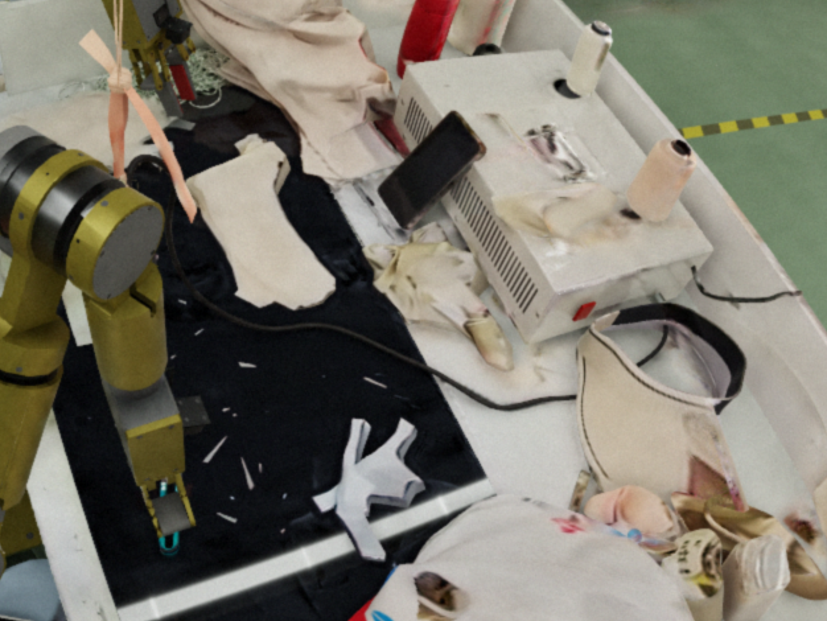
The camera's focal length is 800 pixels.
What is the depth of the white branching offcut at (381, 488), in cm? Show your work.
Actual size ≈ 7.9 cm
Edges: (342, 468), (410, 503)
Size in the image = √((410 − 342)² + (503 − 468)²) = 76 px
Depth = focal length × actual size ÷ size in the image = 800 × 7.9 ÷ 76 = 83.2 cm
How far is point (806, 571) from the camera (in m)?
0.794
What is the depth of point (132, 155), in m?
0.986
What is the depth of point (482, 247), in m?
0.970
